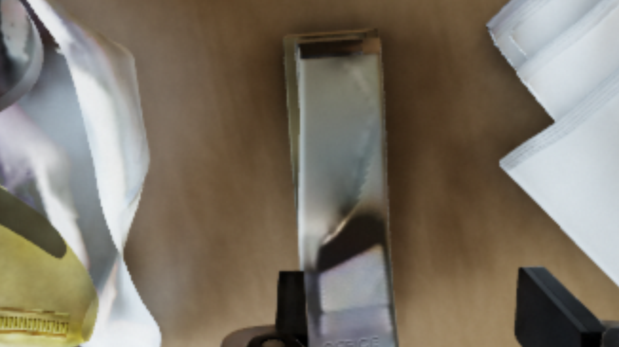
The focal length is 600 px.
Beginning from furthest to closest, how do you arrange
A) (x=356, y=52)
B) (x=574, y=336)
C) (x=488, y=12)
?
(x=488, y=12), (x=356, y=52), (x=574, y=336)

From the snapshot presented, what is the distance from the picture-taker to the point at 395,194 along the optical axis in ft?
0.842

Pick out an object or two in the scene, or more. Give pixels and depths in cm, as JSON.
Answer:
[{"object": "grey stapler", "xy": [357, 332], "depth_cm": 22.0}]

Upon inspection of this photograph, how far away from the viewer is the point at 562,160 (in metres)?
0.222

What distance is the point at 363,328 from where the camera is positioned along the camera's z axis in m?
0.220

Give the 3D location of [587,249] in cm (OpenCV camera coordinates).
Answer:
(11.1, 3.0, 24.1)

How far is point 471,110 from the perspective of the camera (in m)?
0.248

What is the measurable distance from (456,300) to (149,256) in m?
0.138

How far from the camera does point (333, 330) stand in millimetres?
219

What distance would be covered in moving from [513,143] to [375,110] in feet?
0.246

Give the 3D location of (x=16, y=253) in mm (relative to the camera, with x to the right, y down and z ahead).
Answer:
(-106, 29, 216)

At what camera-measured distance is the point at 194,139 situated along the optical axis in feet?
0.815

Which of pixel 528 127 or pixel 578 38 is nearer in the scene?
pixel 578 38

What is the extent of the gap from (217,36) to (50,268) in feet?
0.356

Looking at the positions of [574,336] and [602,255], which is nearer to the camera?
[574,336]

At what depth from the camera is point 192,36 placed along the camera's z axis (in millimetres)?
237

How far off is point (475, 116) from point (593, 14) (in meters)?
0.058

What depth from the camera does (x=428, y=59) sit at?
9.51 inches
